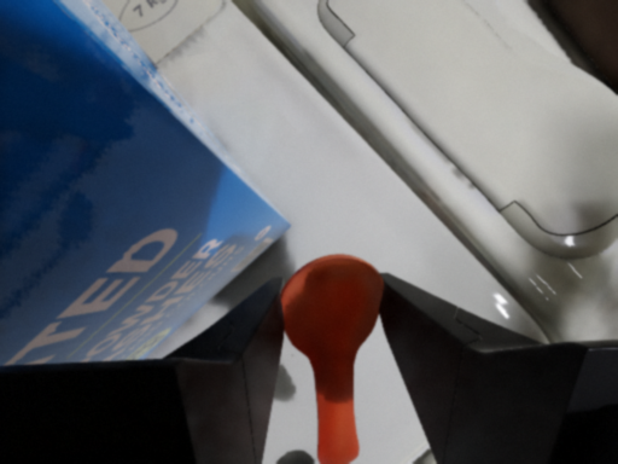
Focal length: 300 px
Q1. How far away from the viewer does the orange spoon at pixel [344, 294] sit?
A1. 4.3 inches.

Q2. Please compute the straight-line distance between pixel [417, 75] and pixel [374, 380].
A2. 10.5 inches.

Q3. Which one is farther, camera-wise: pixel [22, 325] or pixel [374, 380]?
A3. Pixel [374, 380].

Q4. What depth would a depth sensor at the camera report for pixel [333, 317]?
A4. 4.5 inches.

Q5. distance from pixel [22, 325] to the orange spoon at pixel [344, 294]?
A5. 4.0 inches.

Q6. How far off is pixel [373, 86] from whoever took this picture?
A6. 11.0 inches.

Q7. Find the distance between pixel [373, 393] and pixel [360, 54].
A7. 11.8 inches.

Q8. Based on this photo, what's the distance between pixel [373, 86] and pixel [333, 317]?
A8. 9.4 inches.

